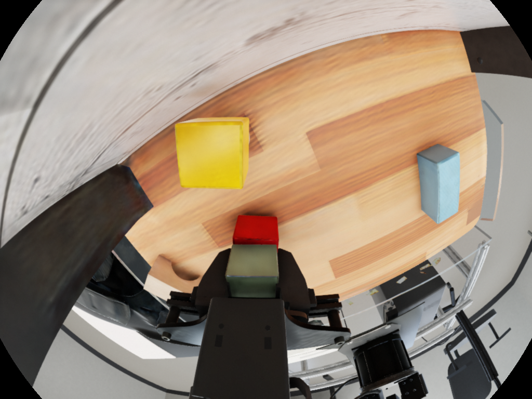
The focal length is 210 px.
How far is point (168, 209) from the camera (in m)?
0.16
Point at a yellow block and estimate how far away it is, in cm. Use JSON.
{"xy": [209, 144], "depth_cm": 7.9}
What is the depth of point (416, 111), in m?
0.12
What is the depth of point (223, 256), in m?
0.13
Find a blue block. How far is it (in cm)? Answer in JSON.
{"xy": [445, 175], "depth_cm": 11.7}
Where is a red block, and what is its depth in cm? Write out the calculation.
Location: (269, 233)
Edge pixels: (234, 230), (278, 234)
Apparent size = sqrt((278 - 234)**2 + (234 - 230)**2) = 44 px
Physical size ~ 3.0 cm
Distance from the camera = focal length * physical size / apparent size = 210 * 3.0 / 44 = 14.3 cm
